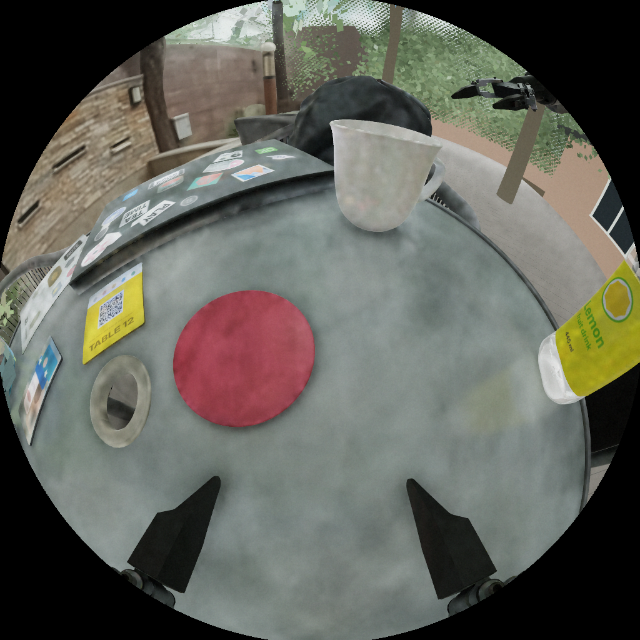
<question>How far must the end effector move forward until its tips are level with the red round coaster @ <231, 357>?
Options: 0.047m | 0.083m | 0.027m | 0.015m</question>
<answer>0.047m</answer>
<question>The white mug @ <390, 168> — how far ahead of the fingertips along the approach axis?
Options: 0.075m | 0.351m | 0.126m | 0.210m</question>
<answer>0.075m</answer>
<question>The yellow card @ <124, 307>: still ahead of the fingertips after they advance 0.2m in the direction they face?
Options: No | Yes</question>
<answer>No</answer>
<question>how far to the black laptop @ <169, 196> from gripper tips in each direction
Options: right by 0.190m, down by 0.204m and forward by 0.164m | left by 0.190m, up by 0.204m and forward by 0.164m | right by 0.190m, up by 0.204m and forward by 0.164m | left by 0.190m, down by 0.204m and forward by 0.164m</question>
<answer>left by 0.190m, up by 0.204m and forward by 0.164m</answer>
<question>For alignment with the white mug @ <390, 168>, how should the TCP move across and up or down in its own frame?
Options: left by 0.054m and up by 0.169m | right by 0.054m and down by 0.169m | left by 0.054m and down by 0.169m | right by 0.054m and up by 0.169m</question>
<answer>right by 0.054m and up by 0.169m</answer>
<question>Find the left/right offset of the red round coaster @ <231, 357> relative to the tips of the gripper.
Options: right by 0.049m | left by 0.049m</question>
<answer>left by 0.049m</answer>
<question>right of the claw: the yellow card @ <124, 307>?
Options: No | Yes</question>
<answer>No</answer>
